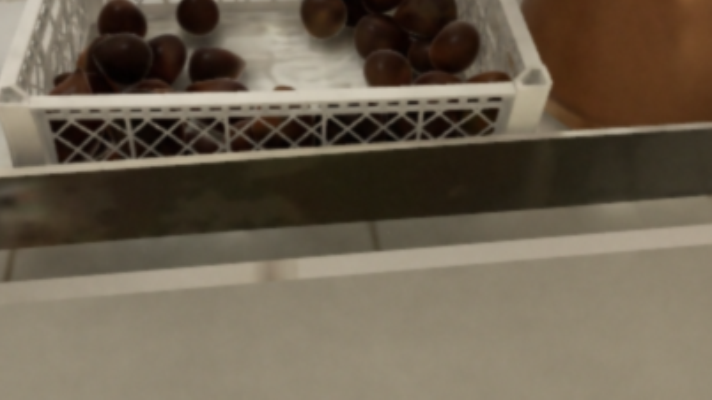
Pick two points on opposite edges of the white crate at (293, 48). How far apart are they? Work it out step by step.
Physical size ≈ 41.9 cm
Edge pixels: (14, 37), (516, 3)
Size in the image = sqrt((516 - 14)^2 + (37 - 3)^2) = 503 px
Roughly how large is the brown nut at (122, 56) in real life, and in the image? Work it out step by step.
Physical size ≈ 5.0 cm
Edge pixels: (105, 39), (144, 77)
Size in the image = sqrt((144 - 105)^2 + (77 - 39)^2) = 54 px
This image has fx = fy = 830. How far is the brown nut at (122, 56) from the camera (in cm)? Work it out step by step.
Distance = focal length * physical size / size in the image = 830 * 5.0 / 54 = 76.9 cm
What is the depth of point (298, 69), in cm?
84.9
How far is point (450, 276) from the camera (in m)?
0.666
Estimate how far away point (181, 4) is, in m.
0.864
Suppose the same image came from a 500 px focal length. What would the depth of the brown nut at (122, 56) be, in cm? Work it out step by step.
Distance = focal length * physical size / size in the image = 500 * 5.0 / 54 = 46.3 cm
